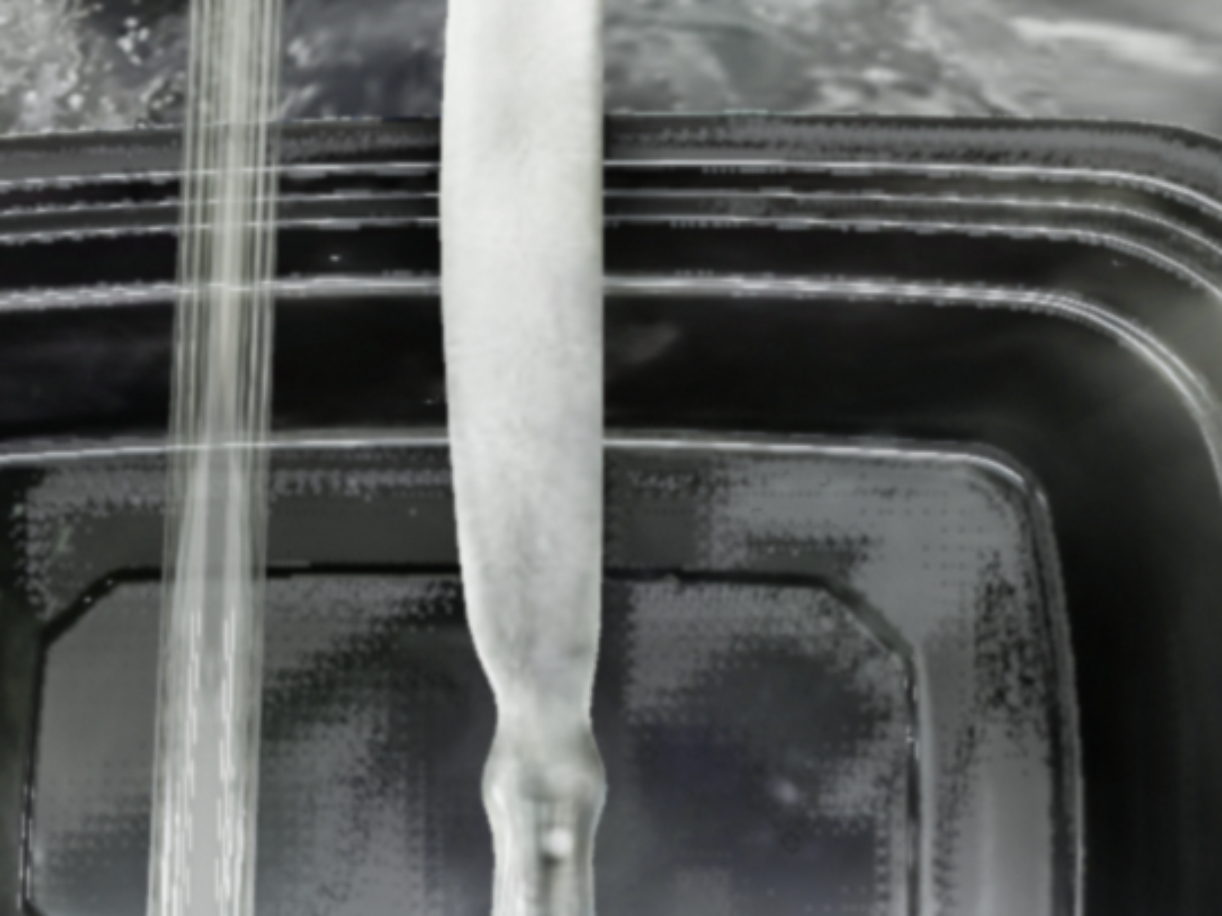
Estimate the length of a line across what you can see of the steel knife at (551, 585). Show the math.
True span: about 1.3 cm
Opposite edges: (463, 585), (600, 585)
Span in the image = 600 - 463 = 137 px
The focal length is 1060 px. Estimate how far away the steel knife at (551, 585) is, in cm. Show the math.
Distance = focal length * true span / span in the image = 1060 * 1.3 / 137 = 10.1 cm
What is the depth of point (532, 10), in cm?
11.1
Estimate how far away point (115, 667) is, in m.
0.168
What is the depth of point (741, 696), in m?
0.159
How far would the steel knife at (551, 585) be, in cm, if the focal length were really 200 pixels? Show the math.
Distance = focal length * true span / span in the image = 200 * 1.3 / 137 = 1.9 cm
